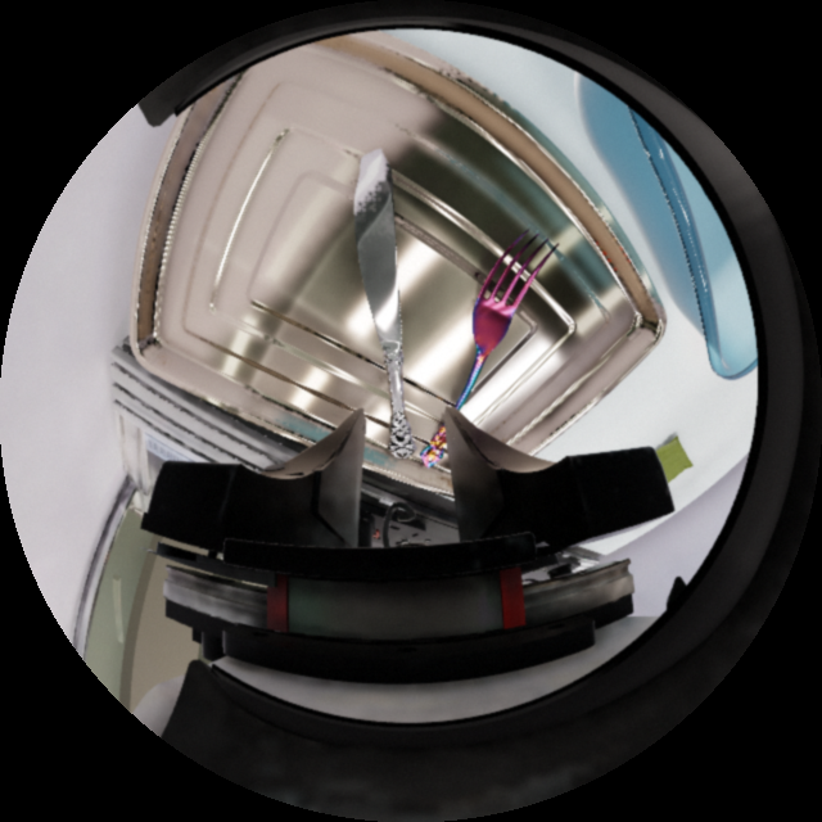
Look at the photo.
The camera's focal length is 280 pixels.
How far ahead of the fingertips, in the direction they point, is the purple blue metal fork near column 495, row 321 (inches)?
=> 2.1 inches
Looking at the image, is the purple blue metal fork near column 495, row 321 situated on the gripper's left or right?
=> Right
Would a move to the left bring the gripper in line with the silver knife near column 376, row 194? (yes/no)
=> Yes
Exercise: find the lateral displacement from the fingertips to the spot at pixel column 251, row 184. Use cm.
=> Left by 8.0 centimeters
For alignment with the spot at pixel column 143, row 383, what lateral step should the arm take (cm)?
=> Left by 25.6 centimeters
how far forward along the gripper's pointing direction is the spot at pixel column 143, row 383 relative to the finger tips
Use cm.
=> 5.4 centimeters
